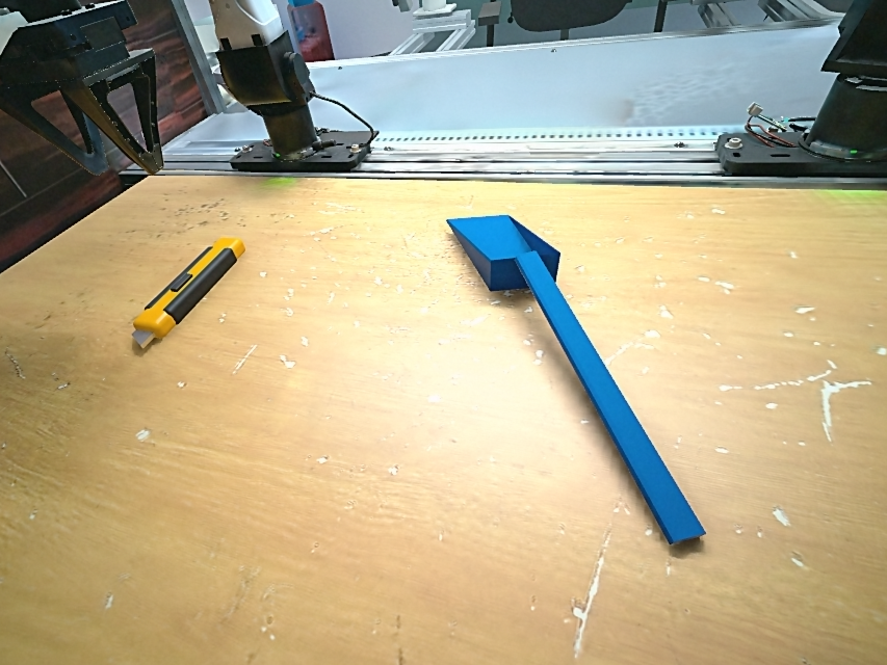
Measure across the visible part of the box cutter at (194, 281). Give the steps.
True size ≈ 14.5 cm
Endpoints: (136, 340), (239, 238)
Size in the image = sqrt((239 - 136)^2 + (340 - 238)^2) = 145 px
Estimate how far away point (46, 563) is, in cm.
25.0
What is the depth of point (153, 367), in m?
0.356
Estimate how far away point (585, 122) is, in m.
0.563
